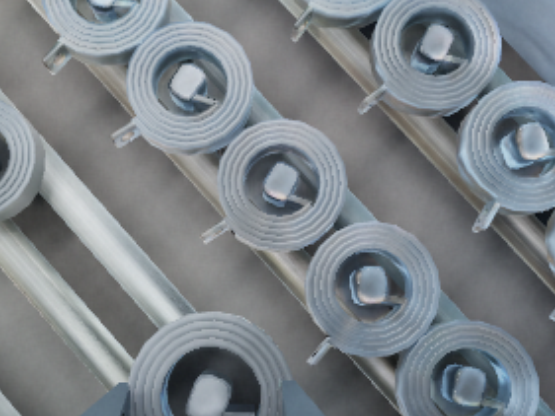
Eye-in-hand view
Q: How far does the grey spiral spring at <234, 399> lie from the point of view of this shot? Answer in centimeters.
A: around 11.5 cm
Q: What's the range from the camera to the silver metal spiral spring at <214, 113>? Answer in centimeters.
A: around 14.5 cm
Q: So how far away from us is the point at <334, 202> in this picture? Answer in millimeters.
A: around 143 mm
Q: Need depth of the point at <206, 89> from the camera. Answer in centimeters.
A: around 15.1 cm
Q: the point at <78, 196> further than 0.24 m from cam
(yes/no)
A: no
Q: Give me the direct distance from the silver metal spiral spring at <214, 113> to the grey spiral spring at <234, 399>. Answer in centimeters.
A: around 5.0 cm
